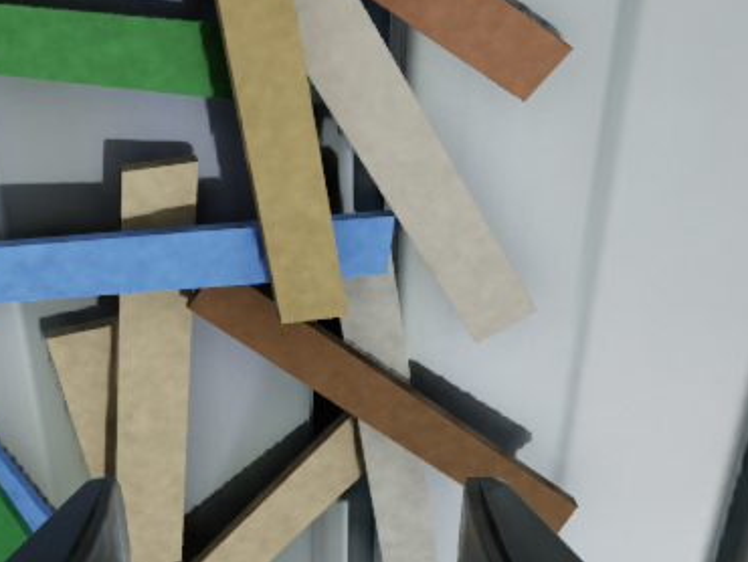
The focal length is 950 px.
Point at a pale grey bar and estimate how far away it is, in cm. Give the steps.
Pixel: (415, 199)
Opposite edges: (332, 115), (402, 74)
Span in pixels = sqrt((402 - 332)**2 + (115 - 74)**2) = 81 px
True span ~ 1.2 cm
Distance = focal length * true span / span in pixels = 950 * 1.2 / 81 = 14.1 cm
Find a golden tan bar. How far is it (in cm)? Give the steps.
Pixel: (265, 104)
Opposite edges: (222, 43), (299, 30)
Span in pixels = sqrt((299 - 222)**2 + (43 - 30)**2) = 78 px
True span ~ 1.1 cm
Distance = focal length * true span / span in pixels = 950 * 1.1 / 78 = 13.4 cm
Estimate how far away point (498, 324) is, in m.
0.166
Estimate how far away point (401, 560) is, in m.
0.188
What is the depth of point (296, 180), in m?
0.144
